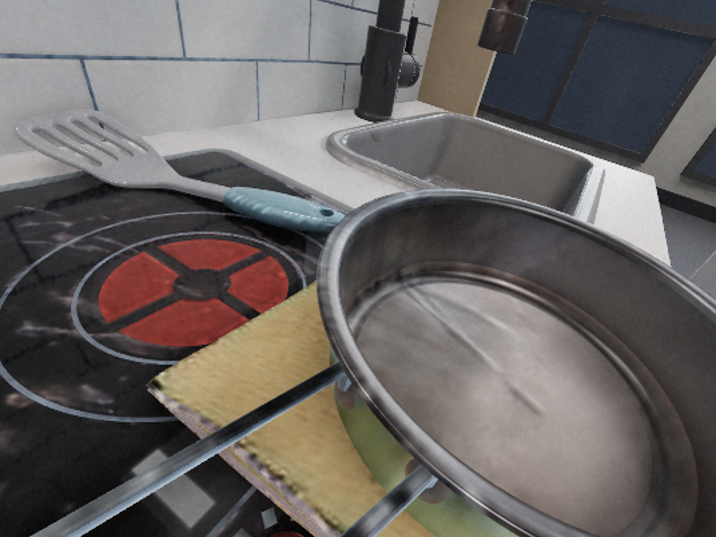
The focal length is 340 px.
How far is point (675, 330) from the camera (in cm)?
9.0
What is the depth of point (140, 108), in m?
0.183
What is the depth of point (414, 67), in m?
0.314
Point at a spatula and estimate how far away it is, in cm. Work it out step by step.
Pixel: (135, 171)
Edge pixels: (33, 117), (302, 230)
Size in the image = √((302 − 33)² + (230 − 117)²) = 292 px
True size ≈ 11.3 cm
Depth = focal length × true size ÷ size in the image = 340 × 11.3 ÷ 292 = 13.2 cm
